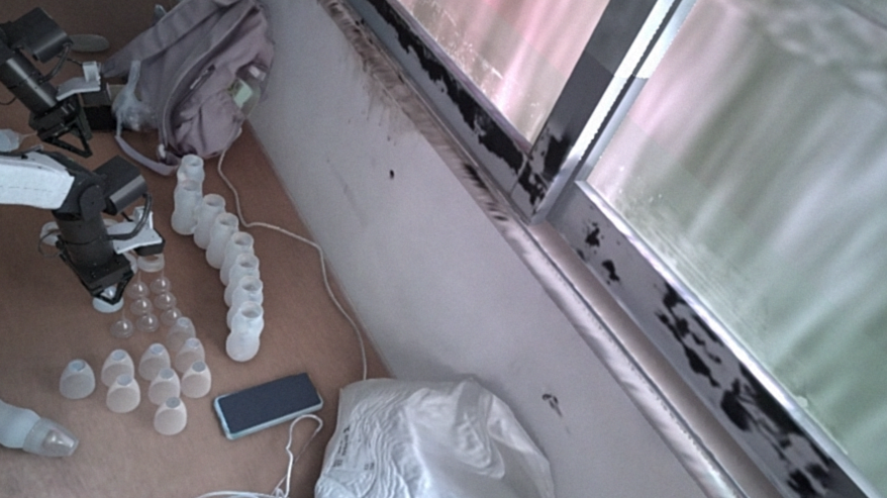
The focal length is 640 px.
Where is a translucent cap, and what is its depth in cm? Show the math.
Position in the image: (119, 393)
Edge pixels: (123, 373), (123, 413)
Size in pixels = 413 - 373 = 40 px
Actual size ≈ 6.0 cm
Depth = focal length · actual size / size in pixels = 640 · 6.0 / 40 = 96.0 cm
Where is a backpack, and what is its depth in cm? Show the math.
Position in the image: (192, 74)
Edge pixels: (147, 29), (241, 124)
Size in pixels = √((241 - 147)² + (124 - 29)²) = 134 px
Actual size ≈ 30.9 cm
Depth = focal length · actual size / size in pixels = 640 · 30.9 / 134 = 147.6 cm
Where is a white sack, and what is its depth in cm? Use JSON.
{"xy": [447, 497], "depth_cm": 86.8}
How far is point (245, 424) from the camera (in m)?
0.974
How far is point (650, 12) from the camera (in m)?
0.712
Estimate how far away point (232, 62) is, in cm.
135.1
